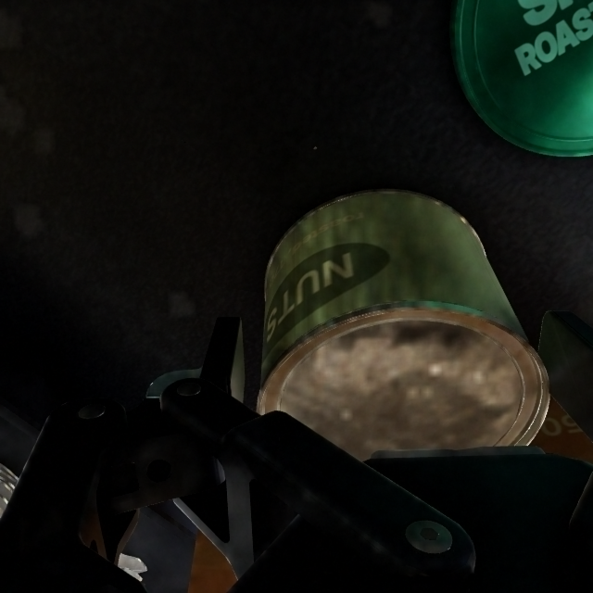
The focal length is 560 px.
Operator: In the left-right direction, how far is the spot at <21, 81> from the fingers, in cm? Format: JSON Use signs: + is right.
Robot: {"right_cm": -10.9}
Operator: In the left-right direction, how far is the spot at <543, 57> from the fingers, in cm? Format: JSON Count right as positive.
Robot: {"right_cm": 4.4}
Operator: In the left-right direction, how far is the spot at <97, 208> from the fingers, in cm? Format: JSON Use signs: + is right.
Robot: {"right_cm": -9.5}
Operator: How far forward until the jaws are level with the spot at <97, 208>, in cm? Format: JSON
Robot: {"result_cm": 3.8}
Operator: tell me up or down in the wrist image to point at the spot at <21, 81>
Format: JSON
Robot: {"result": "up"}
